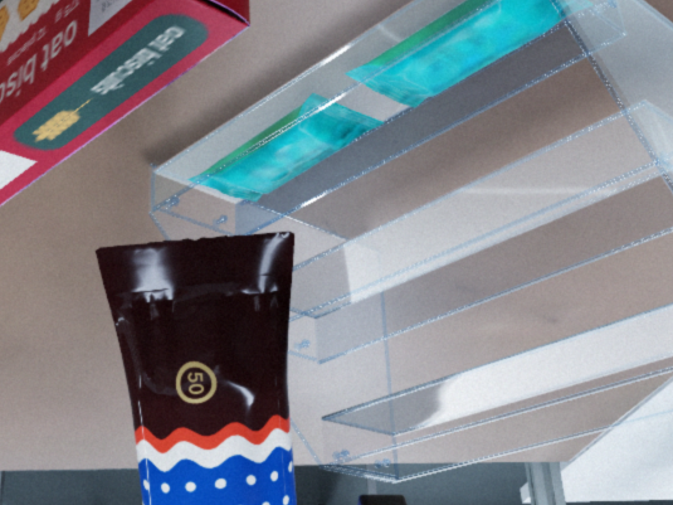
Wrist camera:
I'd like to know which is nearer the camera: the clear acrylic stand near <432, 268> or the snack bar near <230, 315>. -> the snack bar
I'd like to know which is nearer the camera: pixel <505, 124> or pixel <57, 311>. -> pixel <505, 124>
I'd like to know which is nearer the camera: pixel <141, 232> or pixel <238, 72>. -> pixel <238, 72>
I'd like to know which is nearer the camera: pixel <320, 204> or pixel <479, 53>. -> pixel <479, 53>
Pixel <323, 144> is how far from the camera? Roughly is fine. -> 23 inches
